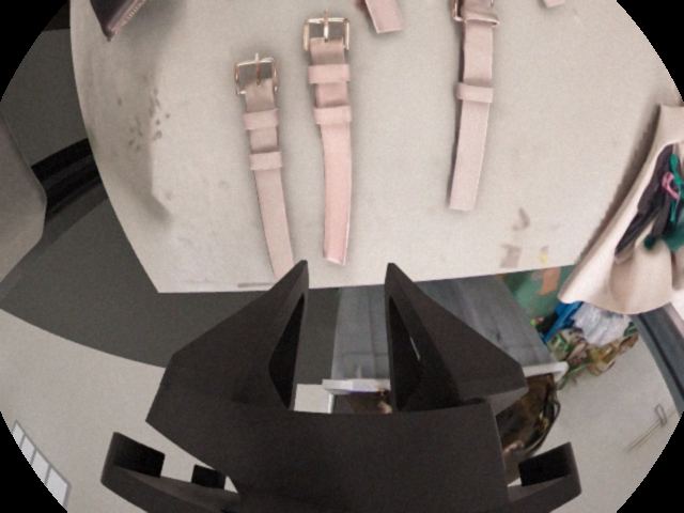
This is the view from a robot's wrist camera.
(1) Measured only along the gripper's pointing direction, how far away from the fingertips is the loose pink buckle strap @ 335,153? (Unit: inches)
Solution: 2.9 in
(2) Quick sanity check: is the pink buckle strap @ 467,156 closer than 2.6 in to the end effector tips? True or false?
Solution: false
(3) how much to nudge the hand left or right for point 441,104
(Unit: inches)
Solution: right: 2.3 in
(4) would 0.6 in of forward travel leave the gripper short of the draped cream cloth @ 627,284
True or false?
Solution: true
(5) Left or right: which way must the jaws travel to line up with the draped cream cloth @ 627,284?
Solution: right
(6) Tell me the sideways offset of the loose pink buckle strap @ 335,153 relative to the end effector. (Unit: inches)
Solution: left: 0.3 in
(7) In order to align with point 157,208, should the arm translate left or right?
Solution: left
